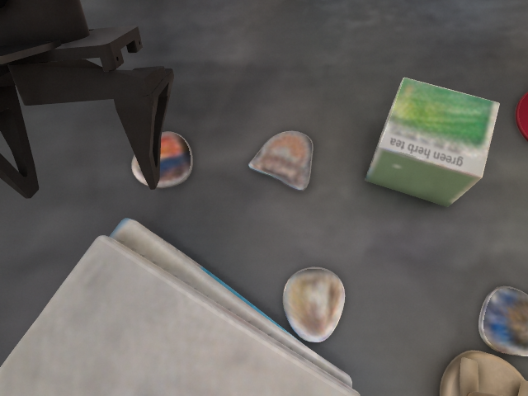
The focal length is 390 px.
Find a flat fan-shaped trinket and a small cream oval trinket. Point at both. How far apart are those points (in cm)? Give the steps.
Flat fan-shaped trinket: pixel (285, 159), depth ≈ 40.3 cm
Small cream oval trinket: pixel (324, 292), depth ≈ 35.4 cm
Offset in the image plane ≈ 13.1 cm
Depth offset = 40.3 - 35.4 = 4.9 cm
Distance = sqrt(offset in the image plane^2 + depth offset^2) = sqrt(13.1^2 + 4.9^2) = 14.0 cm
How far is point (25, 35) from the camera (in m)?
0.197
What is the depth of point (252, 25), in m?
0.474
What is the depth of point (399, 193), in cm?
38.6
